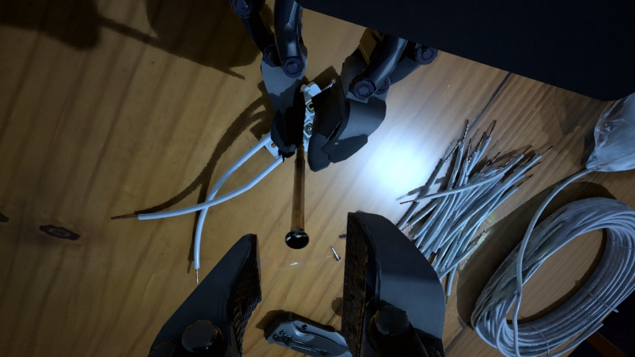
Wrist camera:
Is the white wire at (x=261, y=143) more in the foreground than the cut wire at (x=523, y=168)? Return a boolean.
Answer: true
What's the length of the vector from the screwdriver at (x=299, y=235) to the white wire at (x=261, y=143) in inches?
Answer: 4.8 inches
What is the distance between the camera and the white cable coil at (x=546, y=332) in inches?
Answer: 18.8 inches
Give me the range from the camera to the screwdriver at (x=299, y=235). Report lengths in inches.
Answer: 5.0 inches
